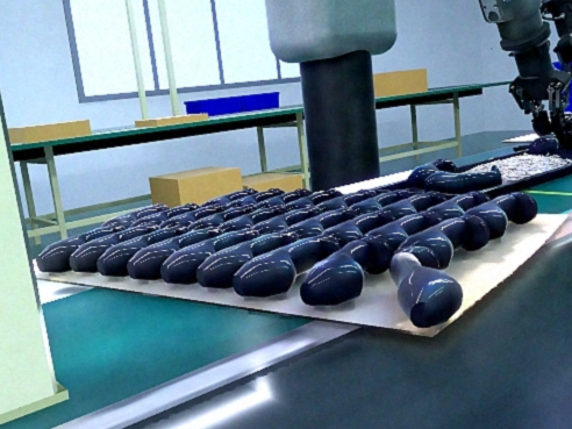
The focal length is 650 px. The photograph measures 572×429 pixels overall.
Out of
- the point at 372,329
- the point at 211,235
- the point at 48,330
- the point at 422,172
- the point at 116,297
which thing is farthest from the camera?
the point at 422,172

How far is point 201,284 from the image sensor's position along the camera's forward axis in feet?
1.626

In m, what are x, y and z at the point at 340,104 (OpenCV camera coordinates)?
(0.093, -0.190, 1.124)

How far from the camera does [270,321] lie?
0.426 m

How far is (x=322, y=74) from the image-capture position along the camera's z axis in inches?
44.15

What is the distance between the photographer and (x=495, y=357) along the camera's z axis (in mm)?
347

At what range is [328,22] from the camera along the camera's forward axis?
1.055 m

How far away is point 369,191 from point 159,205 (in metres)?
0.242

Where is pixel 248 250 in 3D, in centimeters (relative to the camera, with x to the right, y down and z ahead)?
(-2.9, 2.8, 50.1)

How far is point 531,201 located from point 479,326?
9.31 inches

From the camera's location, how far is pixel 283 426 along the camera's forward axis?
0.299 m

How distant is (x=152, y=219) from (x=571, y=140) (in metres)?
0.718

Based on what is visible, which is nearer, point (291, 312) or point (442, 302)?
point (442, 302)

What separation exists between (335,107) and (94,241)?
2.060 ft

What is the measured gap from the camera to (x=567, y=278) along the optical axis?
461mm

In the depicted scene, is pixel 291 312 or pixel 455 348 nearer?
pixel 455 348

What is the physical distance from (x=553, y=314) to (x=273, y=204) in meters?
0.359

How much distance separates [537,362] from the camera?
0.336 meters

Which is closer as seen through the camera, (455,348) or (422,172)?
(455,348)

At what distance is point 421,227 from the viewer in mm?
551

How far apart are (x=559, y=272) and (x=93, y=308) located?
13.64 inches

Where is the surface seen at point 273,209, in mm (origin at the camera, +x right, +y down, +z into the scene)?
(-12, -5, 662)

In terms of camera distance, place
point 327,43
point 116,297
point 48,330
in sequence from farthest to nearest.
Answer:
point 327,43 > point 116,297 > point 48,330
